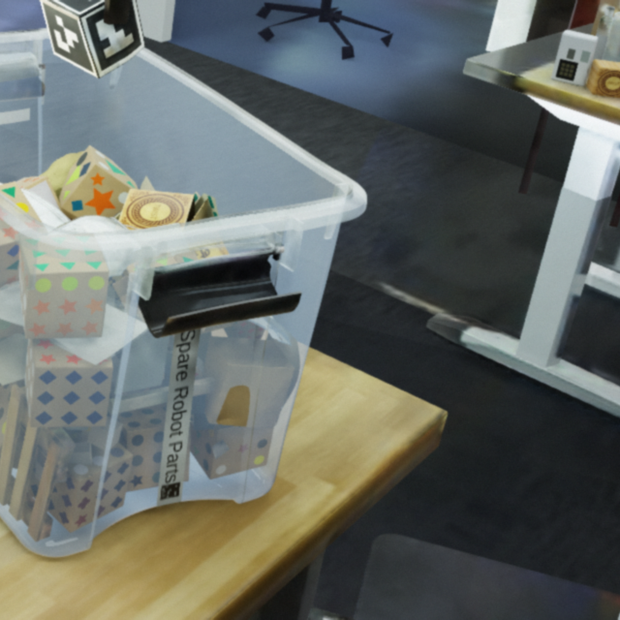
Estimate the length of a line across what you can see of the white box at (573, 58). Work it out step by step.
Physical span: about 10.5 cm
Opposite edges: (567, 84), (581, 33)
Span in the image = sqrt((581 - 567)^2 + (84 - 33)^2) = 53 px
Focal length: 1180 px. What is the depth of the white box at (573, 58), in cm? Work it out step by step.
Distance from the camera = focal length * physical span / span in the image = 1180 * 10.5 / 53 = 233.8 cm
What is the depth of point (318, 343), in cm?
277.2
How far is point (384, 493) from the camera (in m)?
1.13
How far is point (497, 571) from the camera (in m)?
0.94
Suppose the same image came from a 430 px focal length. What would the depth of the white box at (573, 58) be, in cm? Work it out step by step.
Distance from the camera = focal length * physical span / span in the image = 430 * 10.5 / 53 = 85.2 cm
